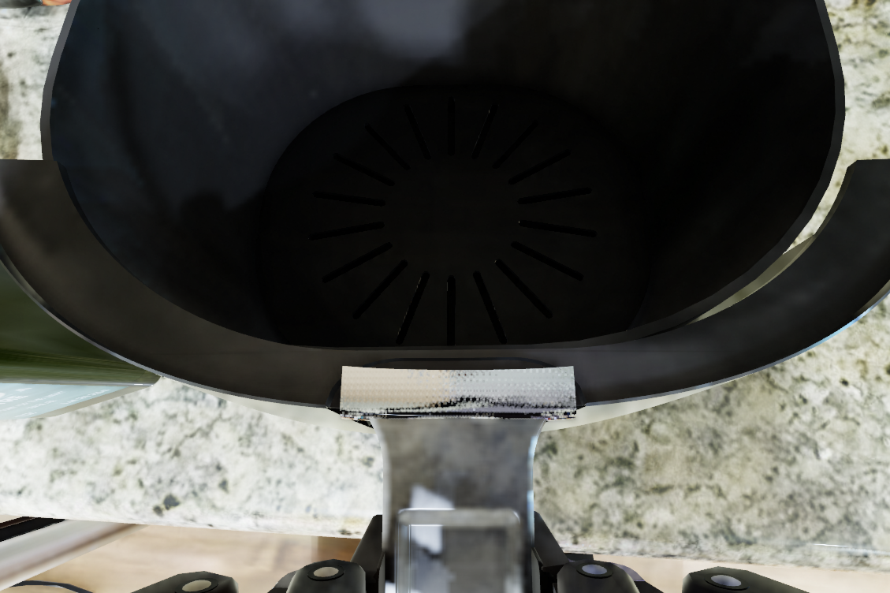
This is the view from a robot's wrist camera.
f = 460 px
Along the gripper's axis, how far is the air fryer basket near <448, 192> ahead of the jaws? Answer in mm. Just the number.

109

